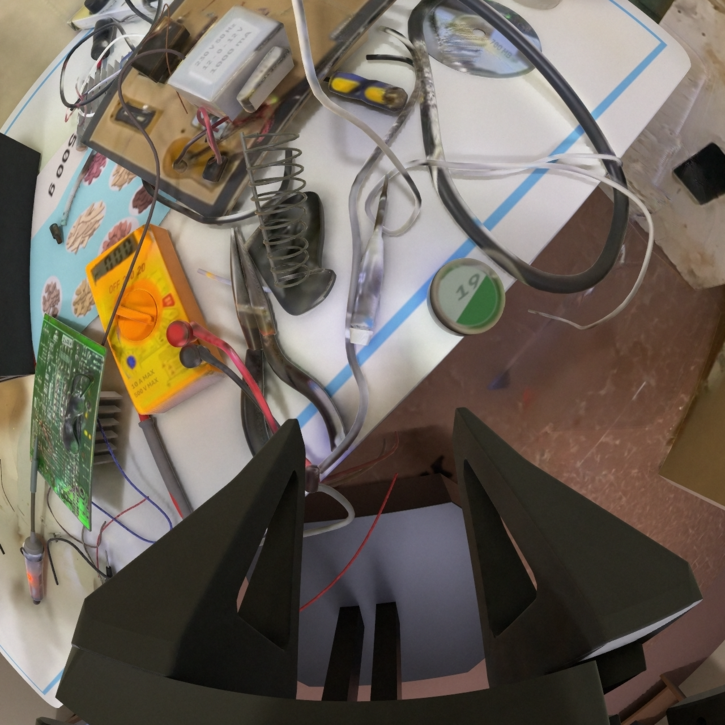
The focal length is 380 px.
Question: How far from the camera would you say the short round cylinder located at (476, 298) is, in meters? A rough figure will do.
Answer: 0.23 m

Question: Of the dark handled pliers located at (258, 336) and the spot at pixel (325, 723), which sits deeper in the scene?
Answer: the dark handled pliers located at (258, 336)

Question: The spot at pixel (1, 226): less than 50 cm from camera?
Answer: yes

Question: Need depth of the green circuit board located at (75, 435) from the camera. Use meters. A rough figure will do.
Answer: 0.23 m

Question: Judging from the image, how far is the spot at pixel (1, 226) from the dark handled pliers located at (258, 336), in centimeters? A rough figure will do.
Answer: 31 cm

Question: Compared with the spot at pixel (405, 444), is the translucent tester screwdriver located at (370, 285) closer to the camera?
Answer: yes

